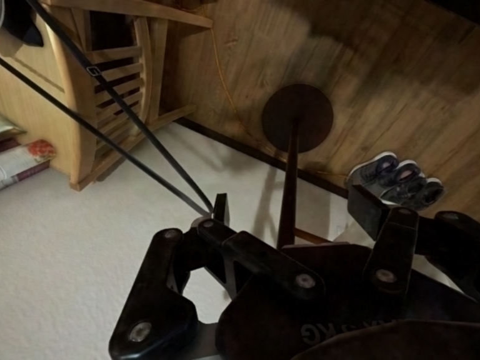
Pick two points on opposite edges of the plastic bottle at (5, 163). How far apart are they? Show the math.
Physical size ≈ 7.0 cm
Endpoints: (1, 152), (10, 176)
Size in pixels = √((10 − 1)² + (176 − 152)²) = 26 px
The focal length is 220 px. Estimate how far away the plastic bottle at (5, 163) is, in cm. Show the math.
Depth = focal length × physical size / size in pixels = 220 × 7.0 / 26 = 59.2 cm
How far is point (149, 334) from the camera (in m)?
0.060
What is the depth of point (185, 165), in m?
1.021
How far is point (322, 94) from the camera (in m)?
1.114
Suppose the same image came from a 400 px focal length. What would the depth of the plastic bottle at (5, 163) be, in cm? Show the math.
Depth = focal length × physical size / size in pixels = 400 × 7.0 / 26 = 107.7 cm
